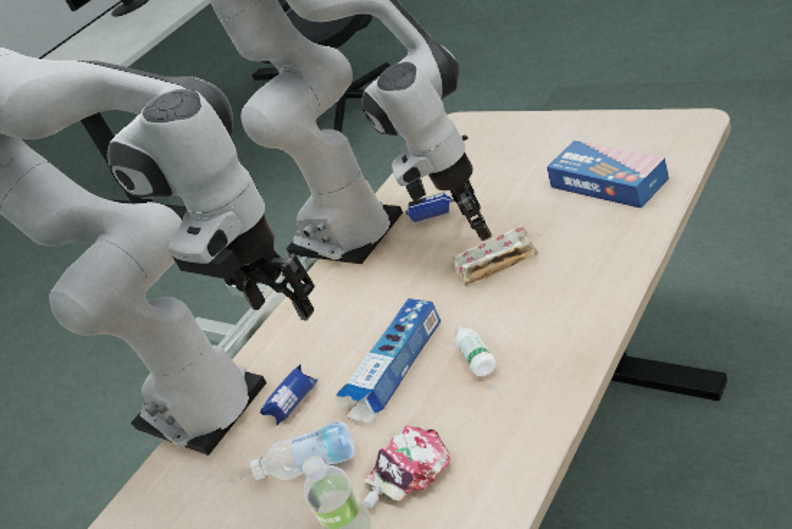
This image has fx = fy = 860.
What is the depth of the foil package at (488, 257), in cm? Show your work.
True span ≈ 14.7 cm
Opposite edges: (456, 273), (529, 239)
Span in the image = √((529 − 456)² + (273 − 239)²) = 81 px
Depth = focal length × true span ÷ span in the image = 860 × 14.7 ÷ 81 = 156.1 cm
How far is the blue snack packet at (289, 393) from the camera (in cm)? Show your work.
True span ≈ 8.9 cm
Opposite edges: (271, 415), (306, 374)
Span in the image = √((306 − 271)² + (415 − 374)²) = 54 px
Depth = focal length × true span ÷ span in the image = 860 × 8.9 ÷ 54 = 141.7 cm
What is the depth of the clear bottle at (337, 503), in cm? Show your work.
True span ≈ 6.1 cm
Opposite edges: (317, 516), (356, 493)
Span in the image = √((356 − 317)² + (516 − 493)²) = 45 px
Depth = focal length × true span ÷ span in the image = 860 × 6.1 ÷ 45 = 116.6 cm
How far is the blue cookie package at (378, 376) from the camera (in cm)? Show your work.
True span ≈ 24.6 cm
Opposite edges: (347, 418), (433, 304)
Span in the image = √((433 − 347)² + (418 − 304)²) = 143 px
Depth = focal length × true span ÷ span in the image = 860 × 24.6 ÷ 143 = 147.9 cm
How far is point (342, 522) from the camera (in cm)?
116.9
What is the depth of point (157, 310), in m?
1.37
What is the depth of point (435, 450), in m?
1.26
